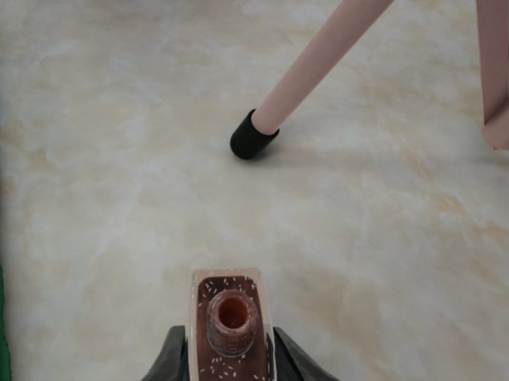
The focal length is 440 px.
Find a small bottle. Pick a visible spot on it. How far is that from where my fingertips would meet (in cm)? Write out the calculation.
Where the fingertips would meet: at (227, 321), depth ~ 12.5 cm
Small bottle: at (223, 347), depth ~ 10.0 cm
Forward = object depth - fingertip depth = 10.0 - 12.5 = -2.5 cm
Right of the fingertips ~ -0.2 cm
Down from the fingertips ~ -0.2 cm
Total distance = sqrt(forward**2 + right**2 + down**2) = sqrt((-2.5)**2 + (-0.2)**2 + (-0.2)**2) = 2.5 cm
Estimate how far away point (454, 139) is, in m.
0.265
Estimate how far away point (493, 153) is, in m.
0.260
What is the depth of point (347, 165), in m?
0.252
